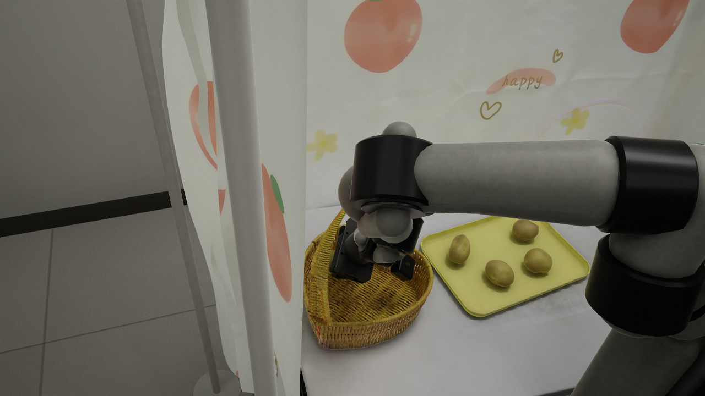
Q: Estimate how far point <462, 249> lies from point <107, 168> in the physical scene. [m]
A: 1.491 m.
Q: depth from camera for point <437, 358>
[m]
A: 0.982 m.
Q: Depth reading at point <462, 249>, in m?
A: 1.114 m.
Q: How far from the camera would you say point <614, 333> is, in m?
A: 0.701 m.
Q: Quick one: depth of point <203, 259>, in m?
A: 2.080 m.
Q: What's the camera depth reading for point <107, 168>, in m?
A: 2.071 m.
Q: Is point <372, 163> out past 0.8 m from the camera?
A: No.
